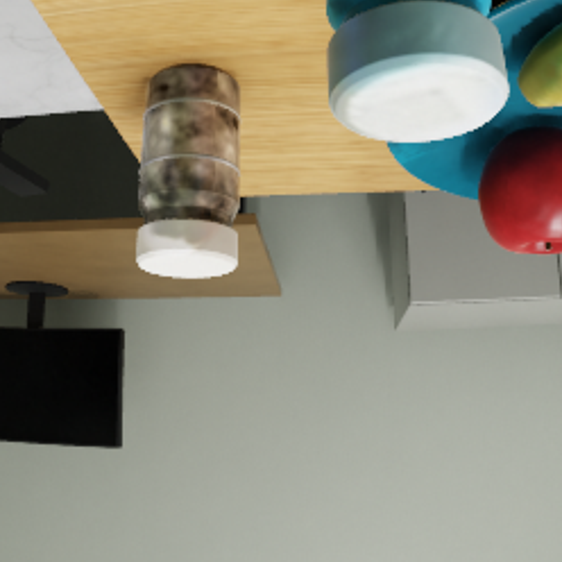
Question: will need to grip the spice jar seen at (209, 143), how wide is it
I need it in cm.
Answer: About 4.1 centimeters.

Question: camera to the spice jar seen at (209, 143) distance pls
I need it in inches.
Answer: It's about 11.2 inches away.

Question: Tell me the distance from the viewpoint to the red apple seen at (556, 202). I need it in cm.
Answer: 31.5 centimeters.

